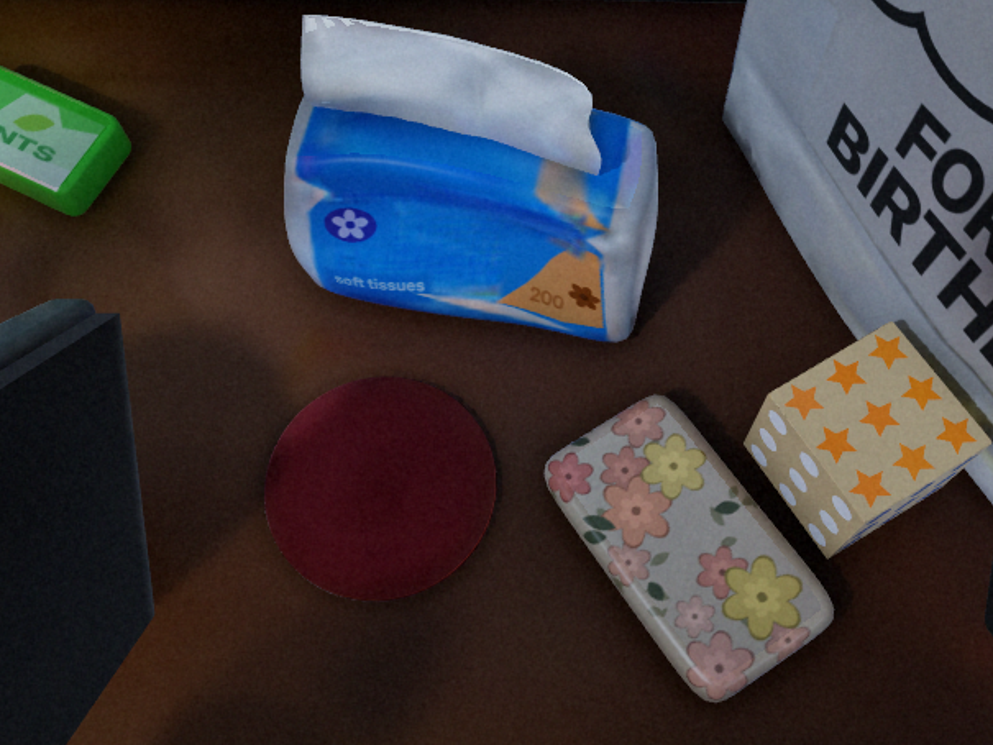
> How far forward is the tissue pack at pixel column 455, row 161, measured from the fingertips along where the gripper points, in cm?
30 cm.
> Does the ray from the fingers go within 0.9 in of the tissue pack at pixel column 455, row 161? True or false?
False.
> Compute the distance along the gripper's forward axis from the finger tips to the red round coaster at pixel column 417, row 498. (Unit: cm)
30 cm.
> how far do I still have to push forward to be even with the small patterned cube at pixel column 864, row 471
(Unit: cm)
26 cm.
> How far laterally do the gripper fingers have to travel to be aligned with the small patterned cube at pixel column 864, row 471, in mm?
107 mm to the right.
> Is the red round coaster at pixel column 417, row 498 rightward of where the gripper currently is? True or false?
False.
